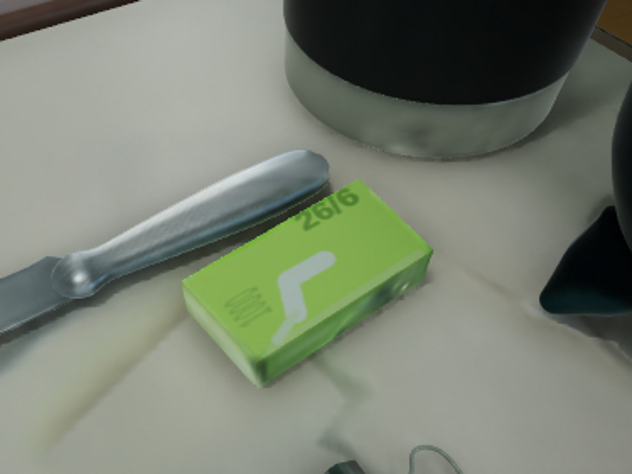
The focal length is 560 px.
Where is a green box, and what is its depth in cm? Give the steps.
Location: (366, 267)
Opposite edges: (213, 338), (399, 217)
Apparent size = √((399 − 213)² + (338 − 217)²) = 222 px
True size ≈ 6.8 cm
Depth = focal length × true size / apparent size = 560 × 6.8 / 222 = 17.2 cm
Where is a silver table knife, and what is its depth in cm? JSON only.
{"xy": [118, 257], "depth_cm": 17.4}
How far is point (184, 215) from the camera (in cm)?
18.3
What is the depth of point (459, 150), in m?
0.211
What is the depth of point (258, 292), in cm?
15.8
